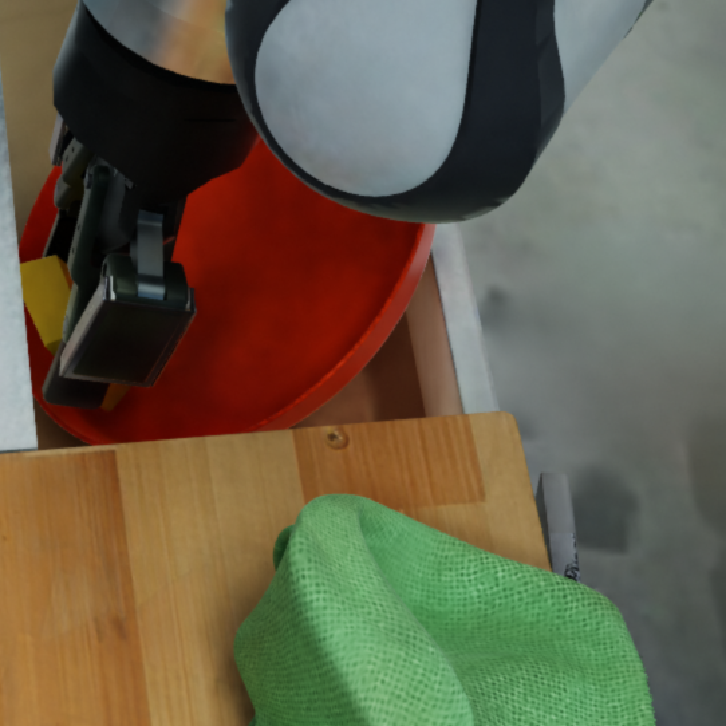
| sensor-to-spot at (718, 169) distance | 185.7 centimeters |
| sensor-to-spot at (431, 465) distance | 99.1 centimeters |
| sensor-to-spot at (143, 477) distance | 97.9 centimeters |
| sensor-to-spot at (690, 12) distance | 193.9 centimeters |
